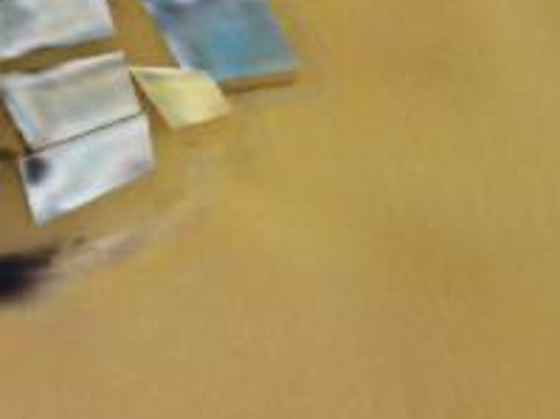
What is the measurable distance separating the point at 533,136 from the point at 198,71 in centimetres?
7.8

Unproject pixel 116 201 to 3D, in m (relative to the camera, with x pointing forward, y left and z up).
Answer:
(0.362, 0.036, 0.002)

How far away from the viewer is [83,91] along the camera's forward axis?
1.219 feet

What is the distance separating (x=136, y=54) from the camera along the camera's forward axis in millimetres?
388

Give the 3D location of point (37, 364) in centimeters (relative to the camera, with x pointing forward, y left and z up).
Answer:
(33.6, 5.0, -3.2)

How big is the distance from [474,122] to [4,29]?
0.113m

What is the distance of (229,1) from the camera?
0.396m

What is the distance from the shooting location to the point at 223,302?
34.6 centimetres

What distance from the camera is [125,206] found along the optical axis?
1.184ft

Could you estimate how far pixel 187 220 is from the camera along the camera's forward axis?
1.178 feet

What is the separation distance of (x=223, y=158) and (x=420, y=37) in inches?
2.36

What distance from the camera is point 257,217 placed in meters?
0.360

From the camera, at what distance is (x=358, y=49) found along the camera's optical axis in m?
0.391

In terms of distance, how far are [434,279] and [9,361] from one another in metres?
0.092

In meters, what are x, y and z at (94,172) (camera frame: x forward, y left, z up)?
(0.360, 0.041, 0.008)

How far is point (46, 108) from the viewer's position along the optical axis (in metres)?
0.368
